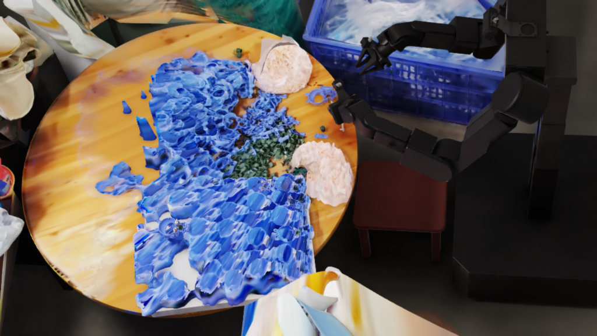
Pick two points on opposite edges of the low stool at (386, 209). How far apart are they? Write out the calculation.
Real size ≈ 33.6 cm
Opposite edges: (353, 208), (445, 213)
Size in pixels = √((445 - 353)² + (213 - 208)²) = 92 px
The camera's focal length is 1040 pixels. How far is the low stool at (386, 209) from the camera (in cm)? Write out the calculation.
Distance from the camera = focal length · real size / size in pixels = 1040 · 33.6 / 92 = 379.8 cm
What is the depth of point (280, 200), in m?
3.28
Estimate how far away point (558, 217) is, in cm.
377.5
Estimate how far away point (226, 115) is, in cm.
351.2
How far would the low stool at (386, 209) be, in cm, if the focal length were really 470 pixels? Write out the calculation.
Distance from the camera = focal length · real size / size in pixels = 470 · 33.6 / 92 = 171.7 cm
